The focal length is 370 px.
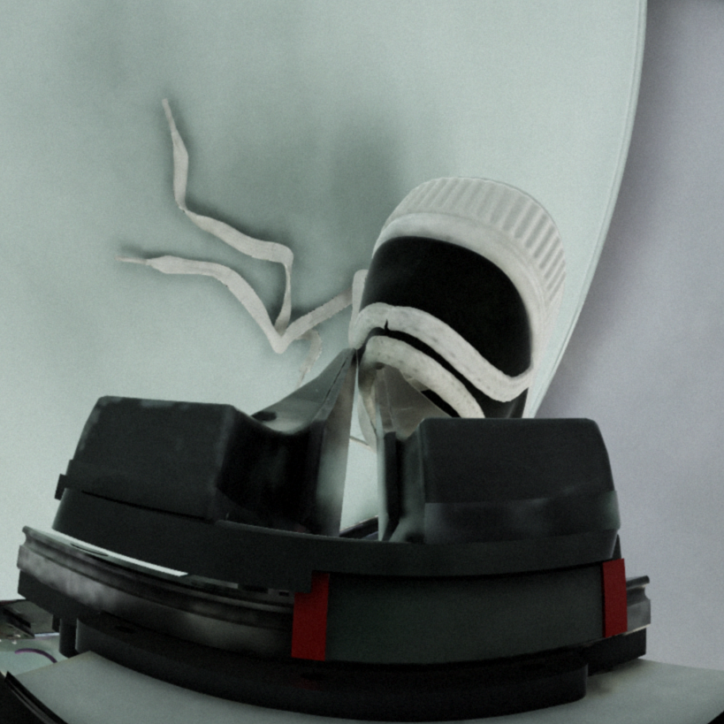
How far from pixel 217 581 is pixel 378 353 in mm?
413

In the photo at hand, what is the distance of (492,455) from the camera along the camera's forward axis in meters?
0.03

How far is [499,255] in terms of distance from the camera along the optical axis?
102mm

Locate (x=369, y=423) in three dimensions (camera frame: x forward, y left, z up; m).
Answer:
(0.166, -0.004, -0.028)

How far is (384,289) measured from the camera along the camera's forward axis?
10.2 centimetres

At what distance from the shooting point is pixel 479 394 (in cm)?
10.3

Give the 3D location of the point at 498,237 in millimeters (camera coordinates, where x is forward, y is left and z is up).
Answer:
(105, -43, 39)

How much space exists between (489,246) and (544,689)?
107 mm

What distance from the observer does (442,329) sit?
3.61 inches

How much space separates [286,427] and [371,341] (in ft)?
0.14

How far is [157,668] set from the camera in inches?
0.79

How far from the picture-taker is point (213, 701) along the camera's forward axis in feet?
0.06

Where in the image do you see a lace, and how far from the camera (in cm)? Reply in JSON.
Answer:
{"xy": [314, 318], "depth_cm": 22.2}

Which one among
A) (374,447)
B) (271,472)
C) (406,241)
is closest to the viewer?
(271,472)

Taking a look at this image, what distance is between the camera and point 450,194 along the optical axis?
4.70 inches

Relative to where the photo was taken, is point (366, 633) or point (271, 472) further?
point (271, 472)
